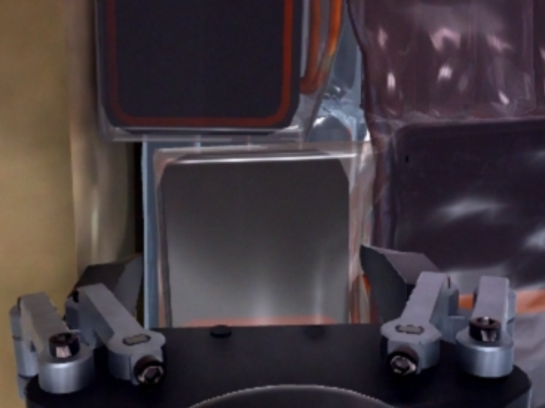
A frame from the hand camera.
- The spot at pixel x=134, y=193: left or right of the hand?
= left
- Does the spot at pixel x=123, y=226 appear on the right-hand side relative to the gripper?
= nope
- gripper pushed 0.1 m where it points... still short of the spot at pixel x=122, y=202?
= nope
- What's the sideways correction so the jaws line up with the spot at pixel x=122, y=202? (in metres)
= left by 0.053
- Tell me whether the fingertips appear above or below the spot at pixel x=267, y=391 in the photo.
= above
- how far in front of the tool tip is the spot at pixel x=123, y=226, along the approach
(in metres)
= 0.053
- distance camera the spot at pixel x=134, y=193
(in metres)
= 0.323
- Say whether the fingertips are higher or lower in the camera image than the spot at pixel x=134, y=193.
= lower
